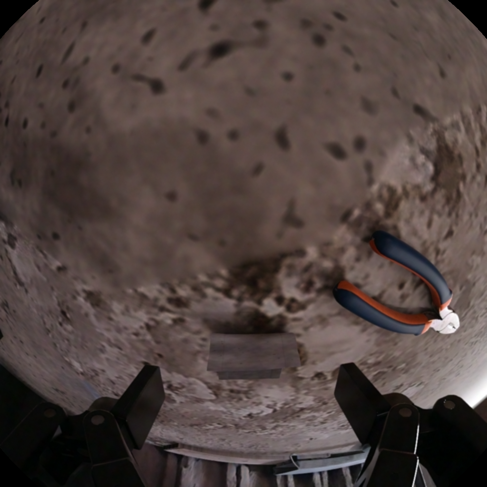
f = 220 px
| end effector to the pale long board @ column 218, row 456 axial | 19.2 cm. |
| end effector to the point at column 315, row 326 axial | 4.3 cm. |
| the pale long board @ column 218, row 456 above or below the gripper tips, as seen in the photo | Below. |
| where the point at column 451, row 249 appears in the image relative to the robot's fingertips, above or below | Above. |
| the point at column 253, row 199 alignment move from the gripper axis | Right by 0.1 cm and up by 8.8 cm. |
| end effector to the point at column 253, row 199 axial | 1.0 cm. |
